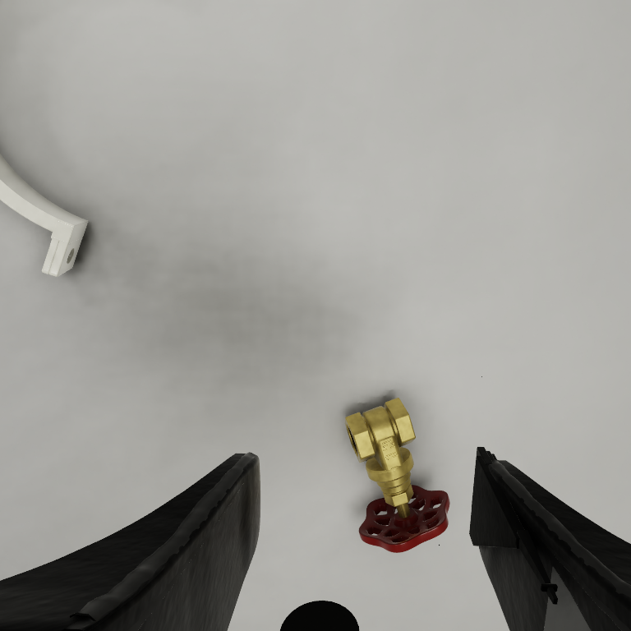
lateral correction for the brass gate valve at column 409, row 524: right
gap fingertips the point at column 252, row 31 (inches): 7.2
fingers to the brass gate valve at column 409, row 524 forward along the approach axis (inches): 4.4
